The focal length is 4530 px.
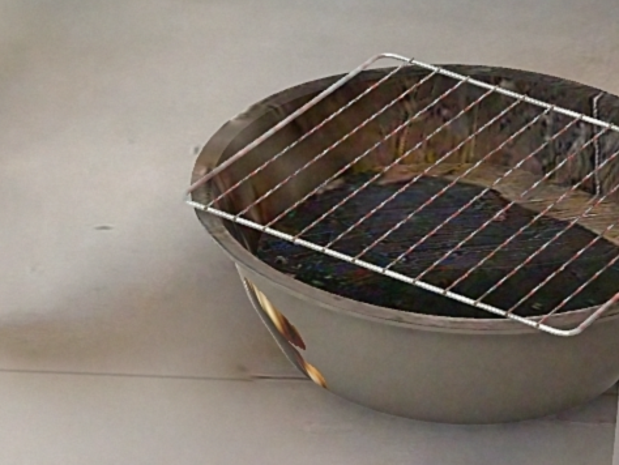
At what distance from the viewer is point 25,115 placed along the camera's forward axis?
11.332 feet

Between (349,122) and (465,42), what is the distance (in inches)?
12.89

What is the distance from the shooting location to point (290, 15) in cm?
362.2

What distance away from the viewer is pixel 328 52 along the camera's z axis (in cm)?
356.8

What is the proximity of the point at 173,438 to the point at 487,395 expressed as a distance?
215 mm

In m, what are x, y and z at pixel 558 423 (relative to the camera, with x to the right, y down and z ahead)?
(0.170, 0.131, 3.104)

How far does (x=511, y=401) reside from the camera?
3074 millimetres

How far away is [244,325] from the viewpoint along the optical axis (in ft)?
10.493

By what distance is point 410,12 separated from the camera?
3.636 metres

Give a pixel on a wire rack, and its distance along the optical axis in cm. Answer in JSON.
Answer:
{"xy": [571, 114], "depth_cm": 325.2}

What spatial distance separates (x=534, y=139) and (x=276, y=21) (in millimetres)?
375

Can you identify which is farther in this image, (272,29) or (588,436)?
(272,29)

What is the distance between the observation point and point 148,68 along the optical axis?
3.530m

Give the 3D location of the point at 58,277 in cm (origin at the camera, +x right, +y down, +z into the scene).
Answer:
(-18.0, 3.2, 324.5)

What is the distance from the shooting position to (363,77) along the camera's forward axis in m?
3.295

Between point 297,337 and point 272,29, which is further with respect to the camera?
point 272,29

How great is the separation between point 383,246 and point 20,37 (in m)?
0.490
